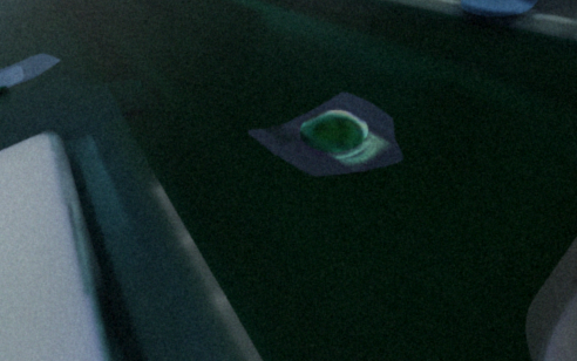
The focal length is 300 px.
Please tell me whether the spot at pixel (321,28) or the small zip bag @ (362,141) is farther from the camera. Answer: spot at pixel (321,28)
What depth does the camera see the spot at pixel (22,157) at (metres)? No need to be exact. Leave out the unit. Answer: 0.17
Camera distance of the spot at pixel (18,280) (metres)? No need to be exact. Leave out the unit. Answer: 0.11
